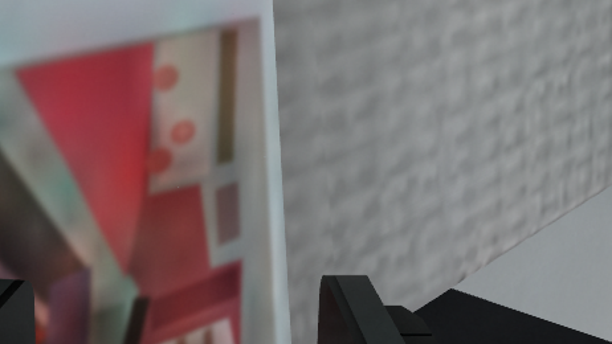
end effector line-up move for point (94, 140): Left: 0.5 inches, then up: 1.1 inches.
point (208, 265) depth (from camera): 7.0 inches.
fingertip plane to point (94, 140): 0.6 inches.
